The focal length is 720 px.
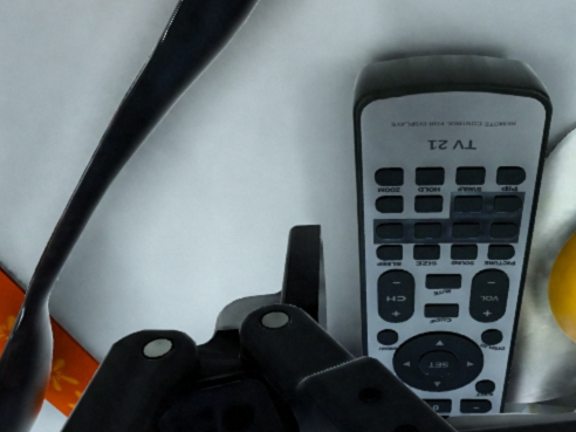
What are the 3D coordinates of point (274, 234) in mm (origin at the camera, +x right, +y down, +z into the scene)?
(-4, 6, 226)

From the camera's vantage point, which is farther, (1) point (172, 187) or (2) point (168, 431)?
(1) point (172, 187)

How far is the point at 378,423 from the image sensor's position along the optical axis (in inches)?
3.50

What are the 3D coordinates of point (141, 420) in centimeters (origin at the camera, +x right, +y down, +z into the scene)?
(-2.0, 2.8, 10.1)

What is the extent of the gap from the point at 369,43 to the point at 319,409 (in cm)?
11.6

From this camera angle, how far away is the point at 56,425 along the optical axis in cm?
28.8

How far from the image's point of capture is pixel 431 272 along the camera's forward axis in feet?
0.671

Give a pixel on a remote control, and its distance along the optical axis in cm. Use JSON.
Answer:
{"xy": [425, 186], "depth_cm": 18.6}

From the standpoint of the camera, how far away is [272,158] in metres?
0.209

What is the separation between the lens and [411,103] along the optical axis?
0.170 m

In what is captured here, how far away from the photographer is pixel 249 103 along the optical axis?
0.653ft

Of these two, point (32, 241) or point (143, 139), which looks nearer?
point (143, 139)

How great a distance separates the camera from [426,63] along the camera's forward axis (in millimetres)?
176

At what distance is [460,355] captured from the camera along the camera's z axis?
0.225m

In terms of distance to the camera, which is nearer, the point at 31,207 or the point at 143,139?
the point at 143,139

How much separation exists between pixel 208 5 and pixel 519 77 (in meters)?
0.073

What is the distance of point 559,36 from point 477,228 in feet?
0.178

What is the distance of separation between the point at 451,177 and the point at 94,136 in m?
0.098
